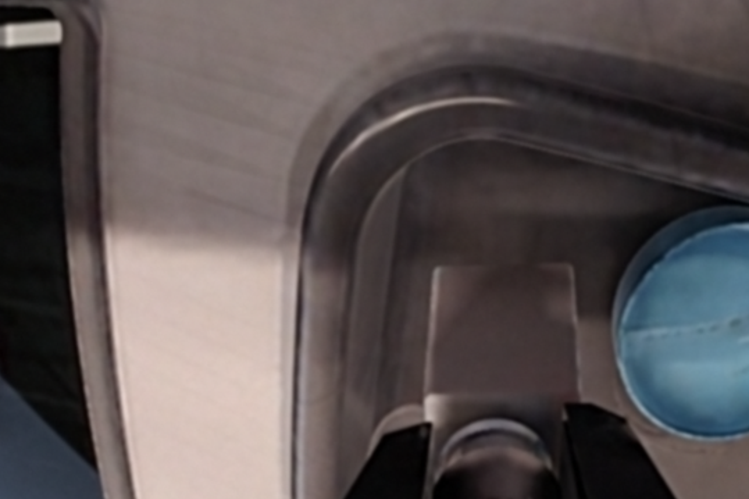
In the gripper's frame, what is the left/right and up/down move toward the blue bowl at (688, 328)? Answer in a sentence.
Move the gripper 7.1 cm to the right and 2.0 cm down.
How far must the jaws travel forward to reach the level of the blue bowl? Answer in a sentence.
Along where the gripper points, the separation between its tips and the blue bowl is 11.0 cm.
